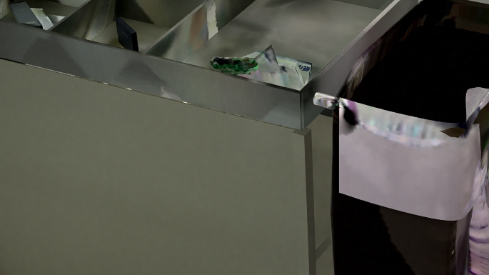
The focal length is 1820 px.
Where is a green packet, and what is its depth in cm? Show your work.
Position in the image: (246, 65)
Opposite edges: (212, 66), (258, 66)
Span in the image = 258 - 212 = 46 px
Actual span ≈ 8.2 cm
Depth = focal length · actual span / span in the image = 1820 · 8.2 / 46 = 324.4 cm
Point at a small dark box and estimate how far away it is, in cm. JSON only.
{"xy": [126, 38], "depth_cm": 338.1}
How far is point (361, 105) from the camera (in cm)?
304.8
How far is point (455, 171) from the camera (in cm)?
300.4
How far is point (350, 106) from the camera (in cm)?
305.8
